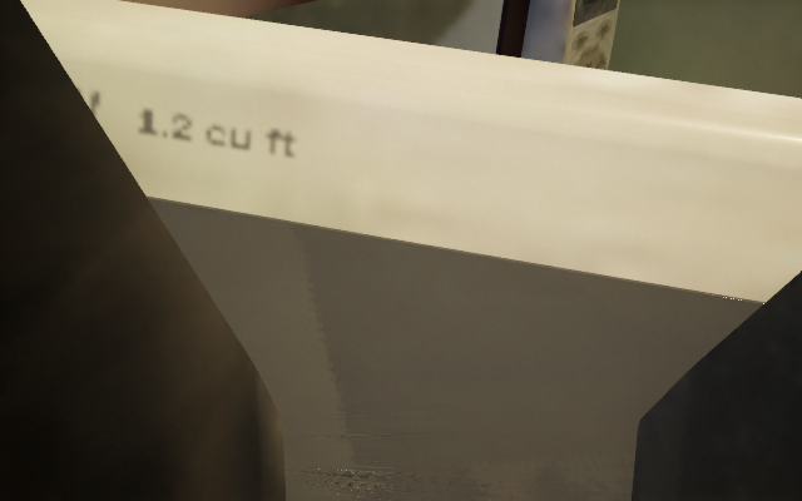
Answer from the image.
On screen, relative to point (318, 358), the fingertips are lower.
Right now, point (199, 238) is 0.100 metres from the gripper tips.
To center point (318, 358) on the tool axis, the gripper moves 0.024 metres left and 0.027 metres down.
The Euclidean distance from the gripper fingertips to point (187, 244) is 0.102 metres.
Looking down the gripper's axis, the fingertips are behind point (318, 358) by 0.087 metres.
